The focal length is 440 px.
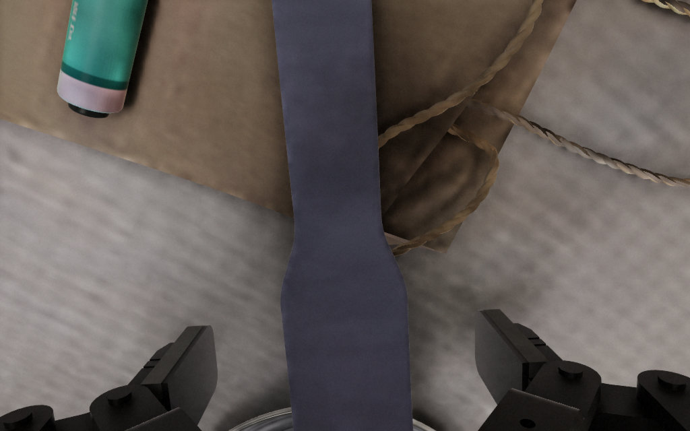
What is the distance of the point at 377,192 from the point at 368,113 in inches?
0.84

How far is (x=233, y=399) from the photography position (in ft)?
0.604

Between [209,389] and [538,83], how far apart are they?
141 mm

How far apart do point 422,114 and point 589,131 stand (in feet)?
0.204

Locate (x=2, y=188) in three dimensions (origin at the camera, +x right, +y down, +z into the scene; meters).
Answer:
(-0.116, -0.009, 0.148)

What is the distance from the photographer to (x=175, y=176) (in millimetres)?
148

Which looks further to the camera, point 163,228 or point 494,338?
point 163,228

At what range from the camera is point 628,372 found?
0.184 meters

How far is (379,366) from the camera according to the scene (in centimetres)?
13.3

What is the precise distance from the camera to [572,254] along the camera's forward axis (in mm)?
163

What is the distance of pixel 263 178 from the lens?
0.142 m

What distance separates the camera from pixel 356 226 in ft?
0.404

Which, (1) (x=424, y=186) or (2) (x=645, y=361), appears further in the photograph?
(2) (x=645, y=361)

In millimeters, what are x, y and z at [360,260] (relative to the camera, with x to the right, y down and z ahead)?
(4, 13, 126)

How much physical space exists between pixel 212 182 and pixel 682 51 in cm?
15.5

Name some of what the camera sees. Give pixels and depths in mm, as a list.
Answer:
- gray spatula (358, 333): 132 mm

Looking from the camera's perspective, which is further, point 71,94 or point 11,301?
point 11,301

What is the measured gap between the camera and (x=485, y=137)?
0.145 metres
